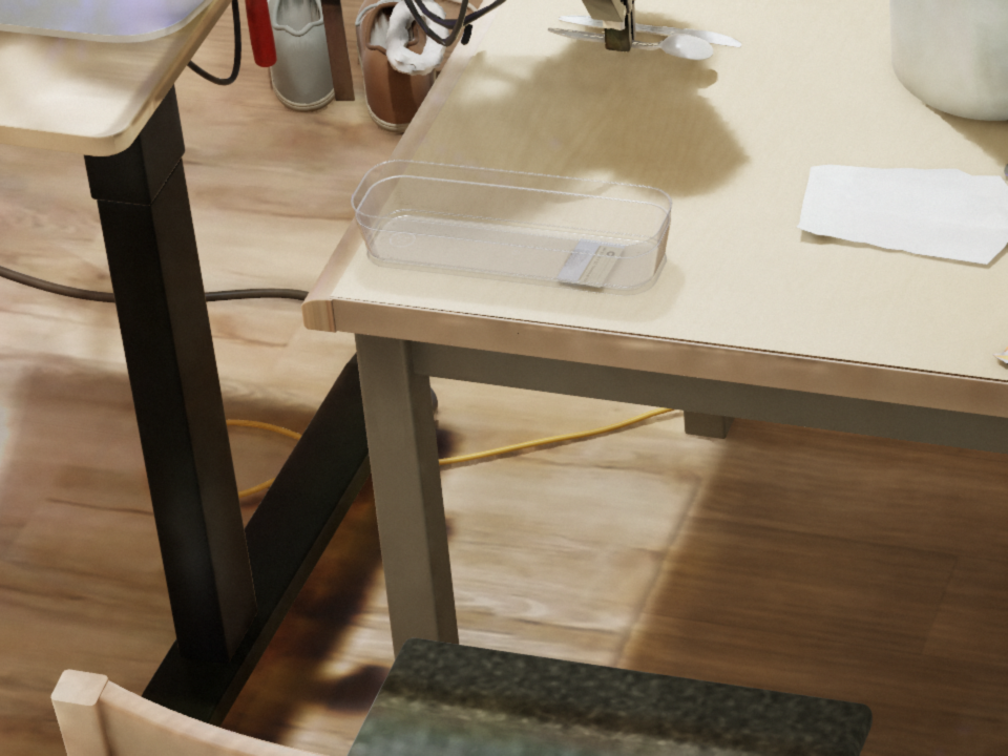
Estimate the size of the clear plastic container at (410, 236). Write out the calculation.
Real size: about 26.1 cm
Opposite edges: (352, 207), (666, 244)
Size in the image = sqrt((666 - 352)^2 + (244 - 207)^2) = 316 px
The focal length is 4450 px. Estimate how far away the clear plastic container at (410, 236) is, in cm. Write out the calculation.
Depth = focal length * real size / size in the image = 4450 * 26.1 / 316 = 367.5 cm
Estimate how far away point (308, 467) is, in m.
4.427
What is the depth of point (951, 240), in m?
3.465
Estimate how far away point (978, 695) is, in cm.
418.3
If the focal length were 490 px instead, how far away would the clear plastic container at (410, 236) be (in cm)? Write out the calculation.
Depth = focal length * real size / size in the image = 490 * 26.1 / 316 = 40.5 cm
